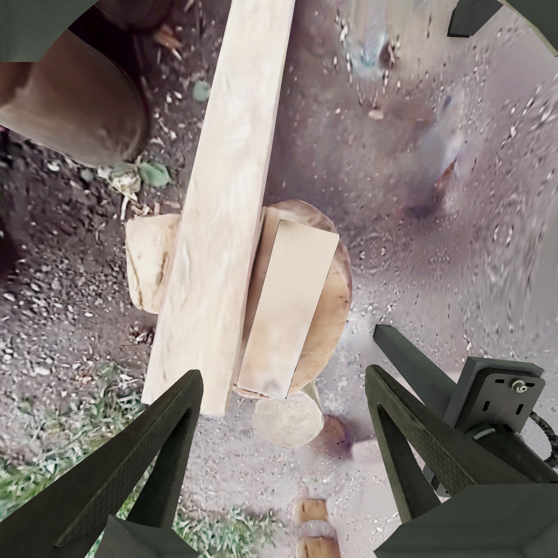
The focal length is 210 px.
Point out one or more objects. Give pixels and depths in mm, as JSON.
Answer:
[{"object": "rectangular block", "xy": [267, 355], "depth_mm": 199}, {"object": "light wooden plank", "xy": [240, 160], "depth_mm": 201}]

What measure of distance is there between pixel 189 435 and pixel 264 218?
18.0 cm

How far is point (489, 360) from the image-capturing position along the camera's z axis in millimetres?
246

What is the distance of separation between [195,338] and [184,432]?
10.0cm

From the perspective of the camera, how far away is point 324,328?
0.791ft

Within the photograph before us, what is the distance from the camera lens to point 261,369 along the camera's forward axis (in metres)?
0.203

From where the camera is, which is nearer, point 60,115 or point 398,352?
point 60,115

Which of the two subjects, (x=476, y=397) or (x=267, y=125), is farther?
(x=476, y=397)

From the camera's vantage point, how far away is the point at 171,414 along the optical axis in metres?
0.071

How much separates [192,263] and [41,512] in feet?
0.520

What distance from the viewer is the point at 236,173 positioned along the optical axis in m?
0.199

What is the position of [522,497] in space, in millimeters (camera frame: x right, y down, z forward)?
(13, 11, 11)

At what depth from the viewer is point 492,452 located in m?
0.226

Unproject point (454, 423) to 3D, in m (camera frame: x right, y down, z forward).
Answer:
(0.224, 0.184, 0.262)

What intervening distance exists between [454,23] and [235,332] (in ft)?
2.064

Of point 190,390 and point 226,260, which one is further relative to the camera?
point 226,260

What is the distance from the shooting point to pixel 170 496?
7.1 cm

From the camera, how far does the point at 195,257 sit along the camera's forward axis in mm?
186
